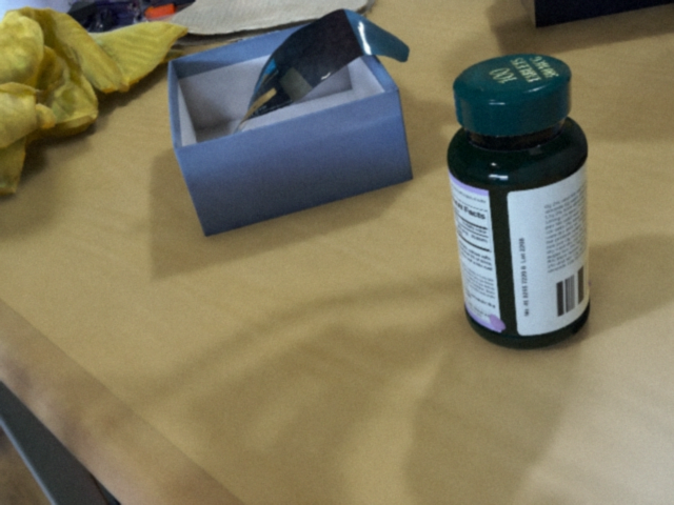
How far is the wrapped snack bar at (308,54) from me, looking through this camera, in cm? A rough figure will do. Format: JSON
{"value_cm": 46}

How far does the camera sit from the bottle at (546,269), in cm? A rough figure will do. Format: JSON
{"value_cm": 28}

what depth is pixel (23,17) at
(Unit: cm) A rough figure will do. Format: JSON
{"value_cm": 60}

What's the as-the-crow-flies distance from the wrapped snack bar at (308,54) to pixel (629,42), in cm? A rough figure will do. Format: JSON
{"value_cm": 24}

